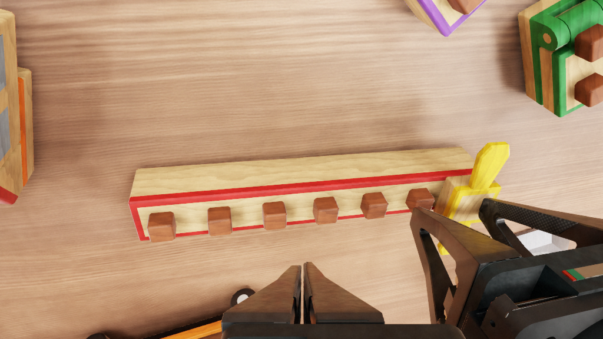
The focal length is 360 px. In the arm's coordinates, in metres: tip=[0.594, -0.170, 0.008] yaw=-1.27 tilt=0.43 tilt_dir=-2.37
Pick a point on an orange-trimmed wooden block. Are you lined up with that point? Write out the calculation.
Orange-trimmed wooden block: pixel (23, 94)
Where the gripper would land: (285, 210)
Offset right in the image: about -0.119 m
Offset up in the image: about 0.082 m
Image right, in the arm's axes = (cos(yaw), sin(yaw)) = (cos(-1.27), sin(-1.27)) = (0.296, -0.955)
Image up, in the arm's axes = (-sin(yaw), cos(yaw)) = (0.955, 0.296)
Move = offset right * image right + offset up * image up = -0.119 * (0.296, -0.955) + 0.082 * (0.955, 0.296) = (0.043, 0.138) m
Target = tip + move = (0.594, -0.170) + (0.043, 0.138) = (0.637, -0.032) m
Length of the move = sqrt(0.043^2 + 0.138^2) = 0.145 m
Lined up (within 0.02 m)? 0.145 >= 0.02, so no
